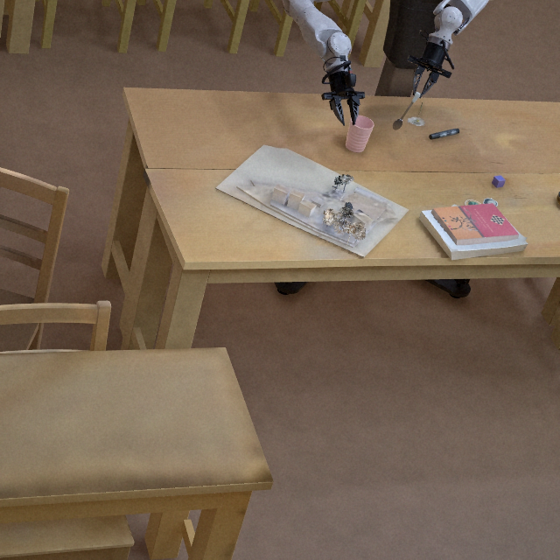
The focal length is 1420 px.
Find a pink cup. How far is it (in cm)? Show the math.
Location: (354, 136)
Endpoints: (350, 151), (364, 116)
Span in pixels = sqrt((364 - 350)**2 + (151 - 116)**2) = 38 px
Real span ~ 12.4 cm
Depth = focal length * real span / span in pixels = 1420 * 12.4 / 38 = 463.4 cm
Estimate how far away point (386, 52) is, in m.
5.014
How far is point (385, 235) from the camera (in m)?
4.362
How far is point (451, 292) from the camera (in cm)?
540.9
